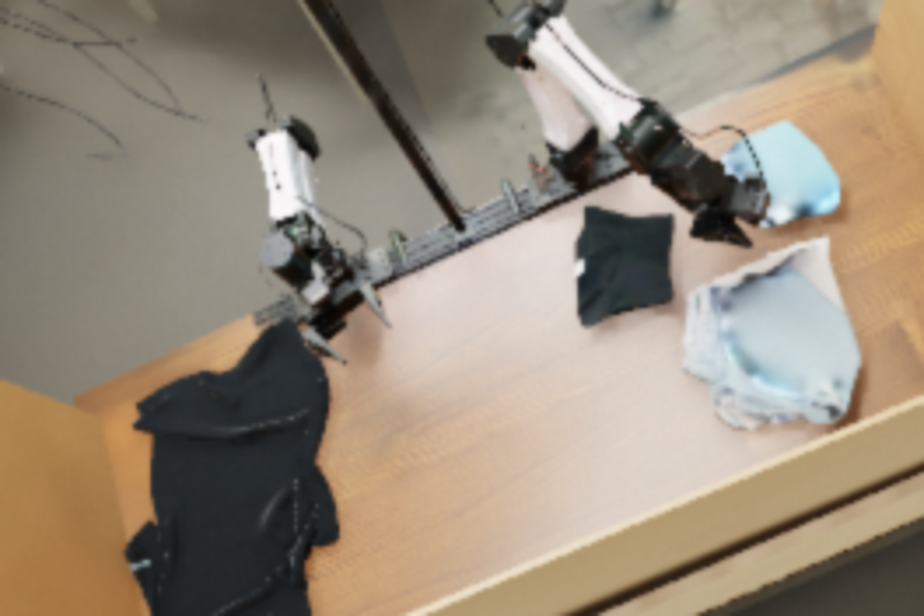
the light blue denim clothes at (743, 330) breadth - 0.3m
the black folded clothes at (621, 253) span across - 0.2m
the light blue denim clothes at (743, 330) camera depth - 1.4m
